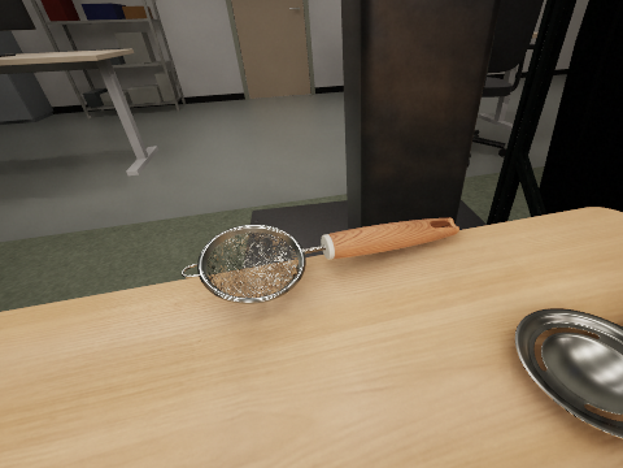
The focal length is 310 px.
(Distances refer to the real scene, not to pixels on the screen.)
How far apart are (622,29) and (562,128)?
1.238 ft

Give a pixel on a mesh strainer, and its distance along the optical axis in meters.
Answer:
(423,232), 0.240 meters

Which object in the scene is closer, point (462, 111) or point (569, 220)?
point (569, 220)

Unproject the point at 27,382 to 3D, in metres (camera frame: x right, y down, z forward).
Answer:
(-0.153, 0.082, 0.188)

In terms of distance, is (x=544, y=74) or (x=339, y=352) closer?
(x=339, y=352)

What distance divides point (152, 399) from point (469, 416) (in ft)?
0.523

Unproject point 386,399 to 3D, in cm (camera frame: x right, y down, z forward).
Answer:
(3.9, 8.4, 15.1)

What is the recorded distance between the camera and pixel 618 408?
12.4cm

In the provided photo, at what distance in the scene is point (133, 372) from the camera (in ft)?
0.605

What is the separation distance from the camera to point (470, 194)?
5.430 feet

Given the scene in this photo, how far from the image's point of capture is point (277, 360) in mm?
178

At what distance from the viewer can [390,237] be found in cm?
23.0

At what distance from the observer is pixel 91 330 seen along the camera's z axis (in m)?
0.215

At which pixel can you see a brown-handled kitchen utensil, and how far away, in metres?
(614, 375), 0.140 metres

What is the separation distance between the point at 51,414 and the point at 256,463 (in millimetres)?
111

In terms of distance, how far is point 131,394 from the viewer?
0.173 m

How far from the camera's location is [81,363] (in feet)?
0.637

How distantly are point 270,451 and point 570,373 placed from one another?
0.156 m

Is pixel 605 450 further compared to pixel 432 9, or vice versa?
pixel 432 9
